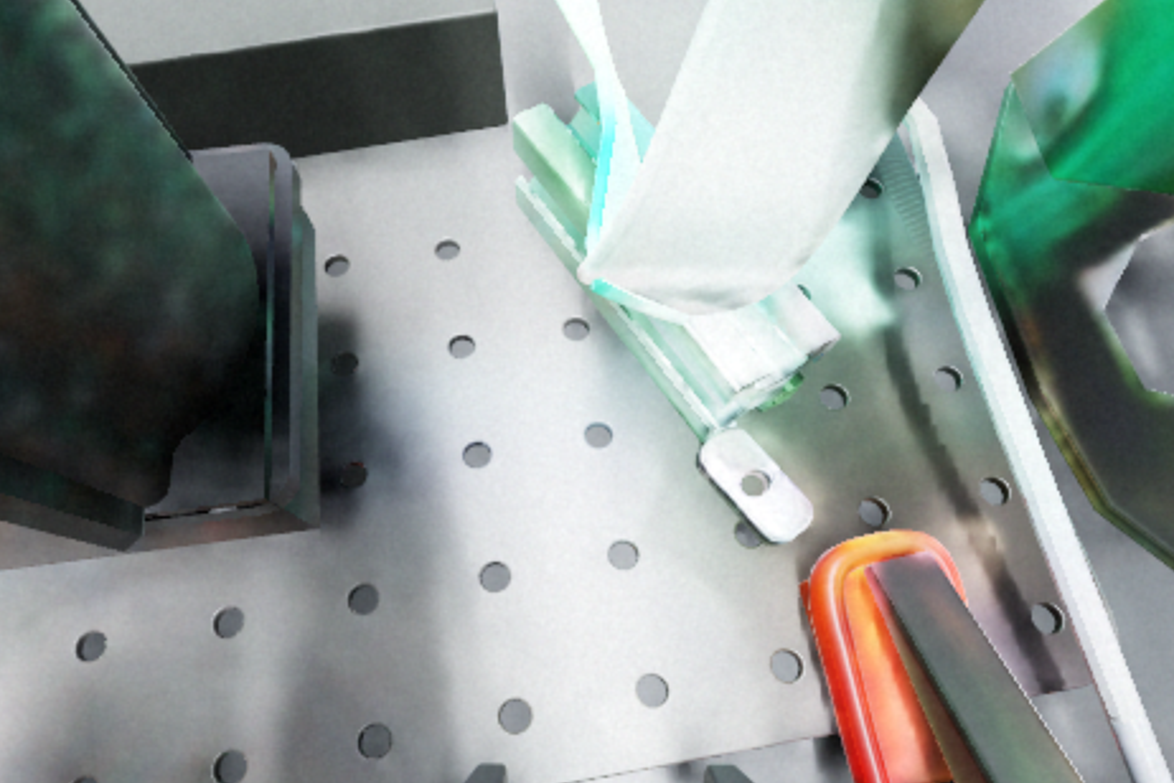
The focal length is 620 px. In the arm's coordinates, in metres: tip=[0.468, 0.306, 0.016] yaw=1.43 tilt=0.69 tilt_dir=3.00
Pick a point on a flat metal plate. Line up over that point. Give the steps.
Flat metal plate: pixel (781, 502)
Going straight down, the gripper lands at: (596, 756)
Offset right in the image ≈ 0.036 m
Offset up in the image ≈ 0.045 m
Image right, in the arm's axes = (cos(yaw), sin(yaw)) = (cos(1.43), sin(1.43)) = (0.140, 0.990)
Image up, in the arm's axes = (-sin(yaw), cos(yaw)) = (-0.990, 0.140)
Move = offset right × image right + offset up × image up = 0.036 × (0.140, 0.990) + 0.045 × (-0.990, 0.140) = (-0.040, 0.042) m
New position = tip + move = (0.468, 0.306) + (-0.040, 0.042) = (0.428, 0.348) m
Length of the move = √((-0.040)² + 0.042²) = 0.058 m
Lined up before the move (within 0.02 m)? 0.058 ≥ 0.02, so no
